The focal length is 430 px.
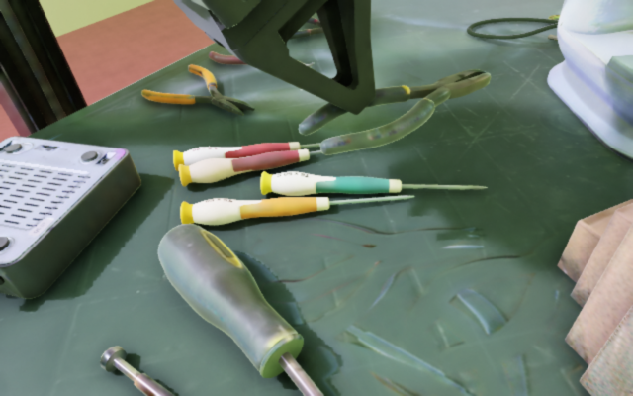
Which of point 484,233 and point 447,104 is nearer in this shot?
point 484,233

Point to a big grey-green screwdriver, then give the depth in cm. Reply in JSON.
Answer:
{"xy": [232, 309], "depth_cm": 18.0}

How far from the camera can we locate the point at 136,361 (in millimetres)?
190

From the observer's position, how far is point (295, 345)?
0.575ft

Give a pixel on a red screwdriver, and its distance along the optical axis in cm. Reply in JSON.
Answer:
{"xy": [226, 167], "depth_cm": 27.6}

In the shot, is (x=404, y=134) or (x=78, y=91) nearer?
(x=404, y=134)

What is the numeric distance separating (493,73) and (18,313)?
38.1cm

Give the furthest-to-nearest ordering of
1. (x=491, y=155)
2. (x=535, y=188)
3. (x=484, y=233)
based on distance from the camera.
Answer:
(x=491, y=155) > (x=535, y=188) > (x=484, y=233)

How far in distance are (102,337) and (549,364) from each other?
0.649 ft

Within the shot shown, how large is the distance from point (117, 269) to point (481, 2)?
0.50 m

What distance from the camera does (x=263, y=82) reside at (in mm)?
391

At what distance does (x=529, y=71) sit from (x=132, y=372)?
0.37m

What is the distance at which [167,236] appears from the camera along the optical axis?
0.21m

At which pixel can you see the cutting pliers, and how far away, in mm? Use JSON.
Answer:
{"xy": [403, 125], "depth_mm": 198}

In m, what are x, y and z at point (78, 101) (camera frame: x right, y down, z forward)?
(-0.403, -0.164, 0.728)

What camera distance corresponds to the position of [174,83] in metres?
0.40

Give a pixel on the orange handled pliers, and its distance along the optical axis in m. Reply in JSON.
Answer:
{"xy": [187, 99], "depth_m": 0.362}

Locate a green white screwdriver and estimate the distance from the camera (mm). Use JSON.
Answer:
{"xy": [289, 187], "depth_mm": 259}

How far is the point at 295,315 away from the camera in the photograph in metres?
0.20

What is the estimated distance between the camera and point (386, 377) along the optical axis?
0.583ft

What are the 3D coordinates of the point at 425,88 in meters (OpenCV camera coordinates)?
(0.058, -0.058, 0.227)

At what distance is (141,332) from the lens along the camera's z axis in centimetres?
20.2
